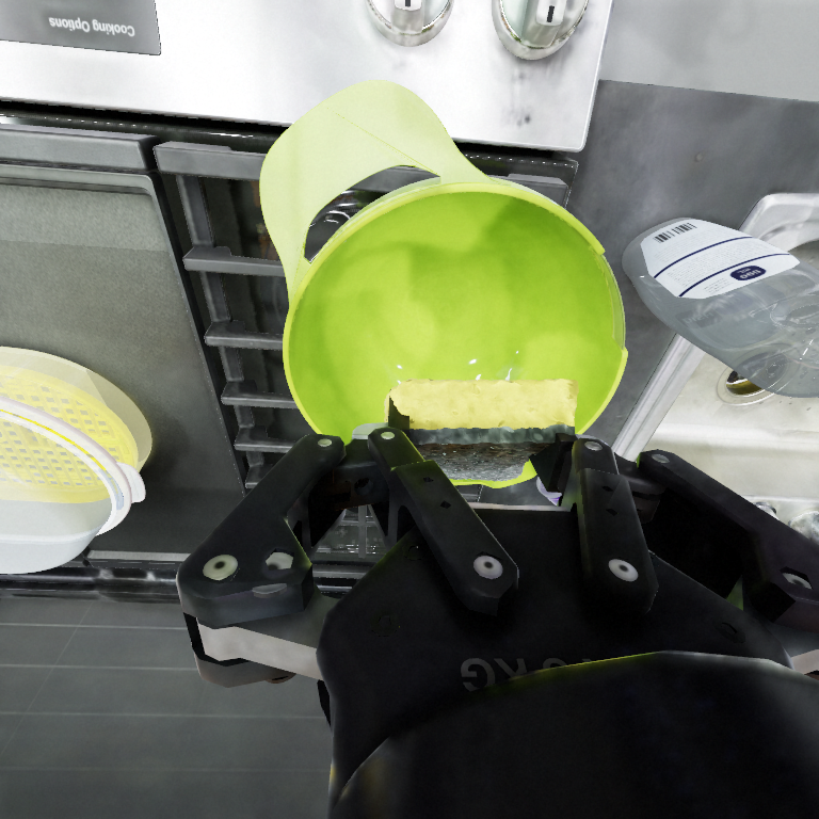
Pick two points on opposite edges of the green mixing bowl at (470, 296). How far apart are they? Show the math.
Physical span ≈ 14.8 cm
Edge pixels: (282, 265), (604, 251)
Span in pixels = √((604 − 282)² + (265 − 251)²) = 322 px
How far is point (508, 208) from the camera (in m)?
0.216
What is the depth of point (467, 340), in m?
0.299
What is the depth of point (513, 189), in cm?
16.1
